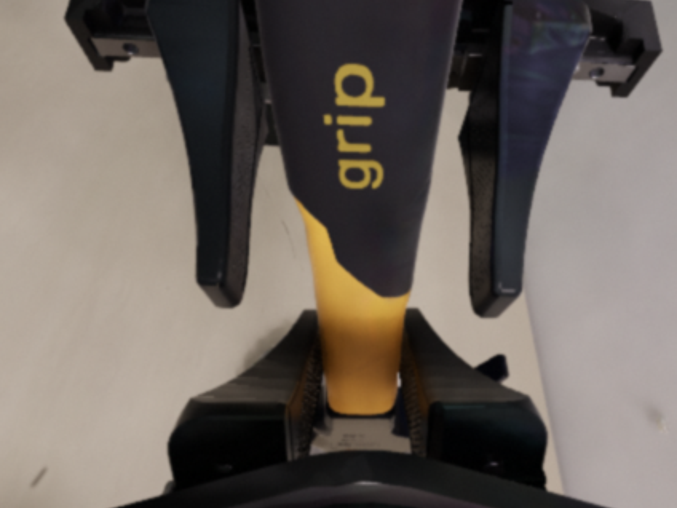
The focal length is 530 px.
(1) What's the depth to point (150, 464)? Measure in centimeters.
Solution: 36.1 centimeters
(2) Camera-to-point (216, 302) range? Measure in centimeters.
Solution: 13.2 centimeters
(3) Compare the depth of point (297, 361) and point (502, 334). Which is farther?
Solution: point (502, 334)
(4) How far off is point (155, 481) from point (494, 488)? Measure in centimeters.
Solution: 32.7 centimeters
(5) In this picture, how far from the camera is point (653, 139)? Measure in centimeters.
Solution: 61.9 centimeters
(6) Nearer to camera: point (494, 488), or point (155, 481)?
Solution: point (494, 488)
